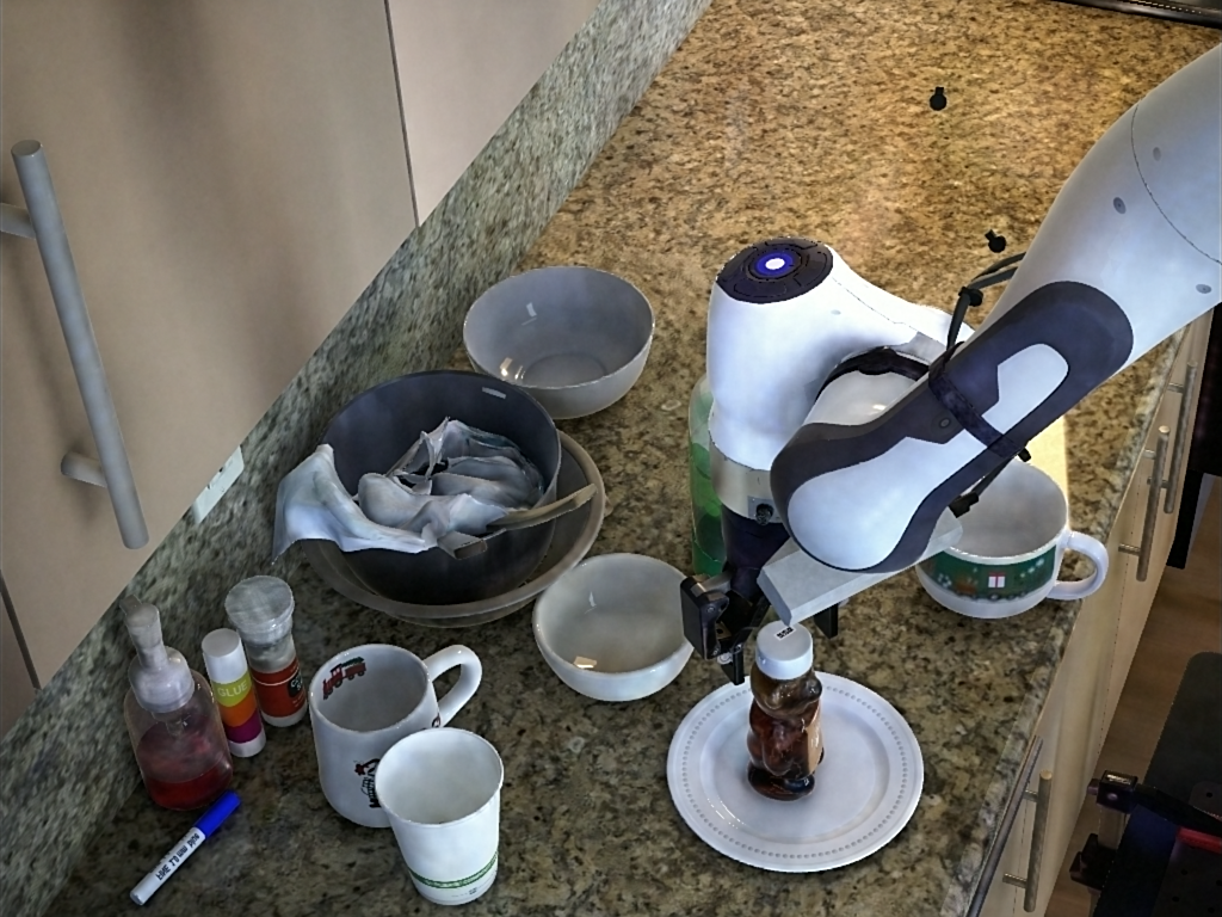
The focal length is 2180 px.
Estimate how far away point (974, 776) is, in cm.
161.6
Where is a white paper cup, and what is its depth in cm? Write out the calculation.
Location: (439, 762)
Endpoints: (439, 727), (439, 903)
Size in the image = 903 - 727 = 176 px
Real size ~ 12.8 cm
Depth = focal length * real size / size in the image = 2180 * 12.8 / 176 = 158.5 cm
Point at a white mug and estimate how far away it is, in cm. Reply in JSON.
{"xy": [399, 697], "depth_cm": 164.2}
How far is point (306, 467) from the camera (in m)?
1.70
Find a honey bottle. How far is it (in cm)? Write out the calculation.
Location: (790, 738)
Endpoints: (748, 729), (822, 733)
Size in the image = sqrt((822 - 748)**2 + (733 - 729)**2) = 74 px
Real size ~ 5.7 cm
Depth = focal length * real size / size in the image = 2180 * 5.7 / 74 = 167.9 cm
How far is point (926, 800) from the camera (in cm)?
160.2
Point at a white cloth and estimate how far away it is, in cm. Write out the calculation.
Location: (495, 465)
Endpoints: (274, 519), (530, 461)
Size in the image = sqrt((530 - 274)**2 + (519 - 461)**2) = 262 px
Real size ~ 21.1 cm
Depth = focal length * real size / size in the image = 2180 * 21.1 / 262 = 175.6 cm
